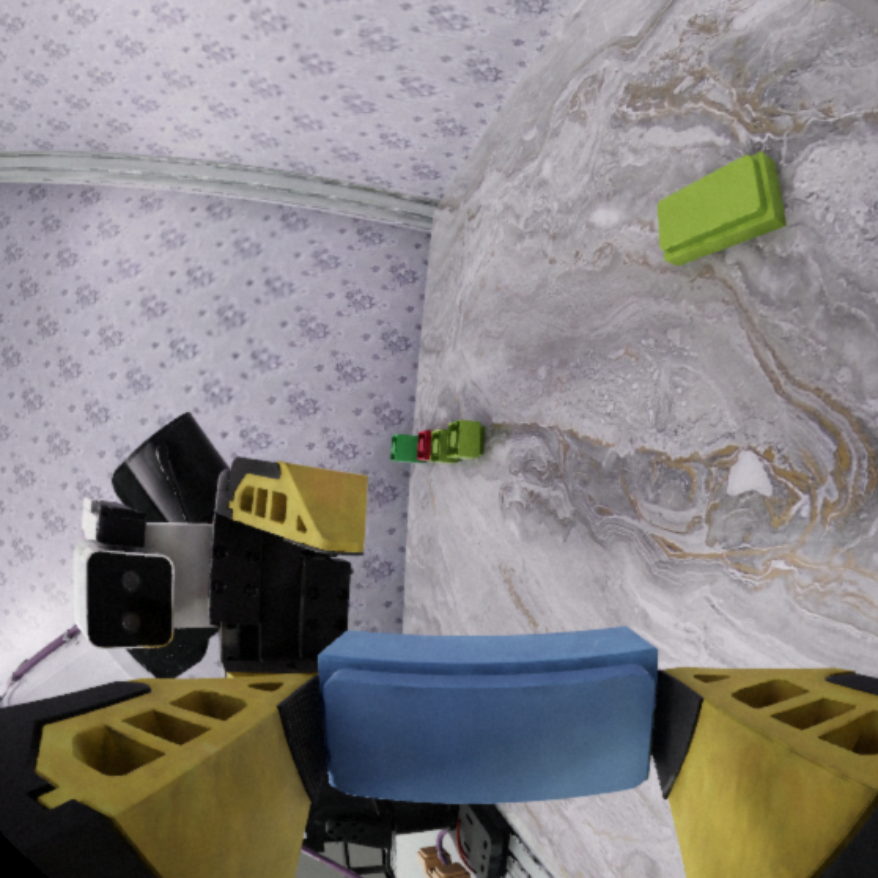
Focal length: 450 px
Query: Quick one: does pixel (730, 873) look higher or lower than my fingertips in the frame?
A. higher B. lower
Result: B
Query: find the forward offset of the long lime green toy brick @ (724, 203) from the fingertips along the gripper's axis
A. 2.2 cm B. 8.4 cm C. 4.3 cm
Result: B
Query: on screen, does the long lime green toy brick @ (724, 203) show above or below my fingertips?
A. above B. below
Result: A
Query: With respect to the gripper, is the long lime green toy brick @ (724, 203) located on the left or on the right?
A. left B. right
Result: B
